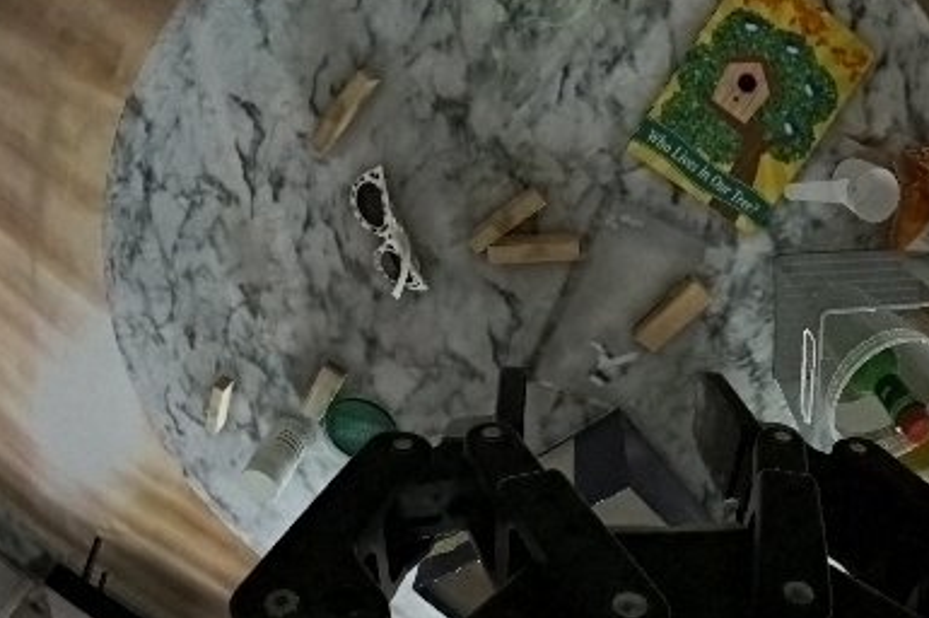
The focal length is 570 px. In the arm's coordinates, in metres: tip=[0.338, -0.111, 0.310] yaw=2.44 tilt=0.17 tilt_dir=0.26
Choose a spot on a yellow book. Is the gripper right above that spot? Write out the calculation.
Yellow book: at (751, 68)
Spot straight below the gripper: (591, 170)
Offset right in the picture ~ 0.122 m
Offset up in the picture ~ 0.100 m
Picture right, in the arm's axes = (cos(yaw), sin(yaw)) = (cos(2.44), sin(2.44)) = (-0.764, 0.645)
Picture up, in the arm's axes = (-sin(yaw), cos(yaw)) = (-0.645, -0.764)
Move = offset right * picture right + offset up * picture up = 0.122 * (-0.764, 0.645) + 0.100 * (-0.645, -0.764) = (-0.158, 0.002) m
Target = tip + move = (0.338, -0.111) + (-0.158, 0.002) = (0.180, -0.109) m
Length of the move = sqrt((-0.158)**2 + 0.002**2) = 0.158 m
Lined up (within 0.02 m)? 0.158 >= 0.02, so no
